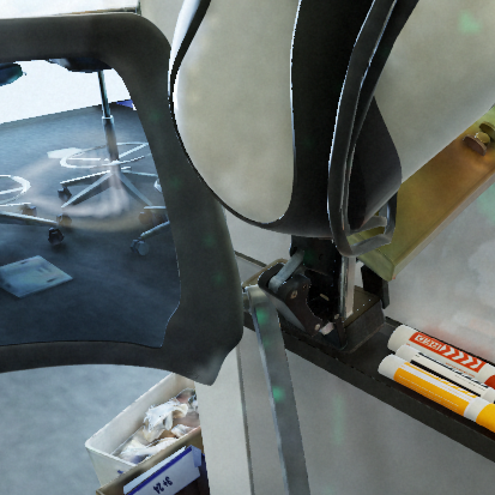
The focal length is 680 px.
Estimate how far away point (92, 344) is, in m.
0.583
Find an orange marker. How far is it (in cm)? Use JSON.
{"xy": [462, 397], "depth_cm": 48.6}
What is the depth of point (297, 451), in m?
0.526
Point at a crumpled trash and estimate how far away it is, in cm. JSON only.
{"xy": [163, 412], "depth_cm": 171.3}
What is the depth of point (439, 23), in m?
0.235
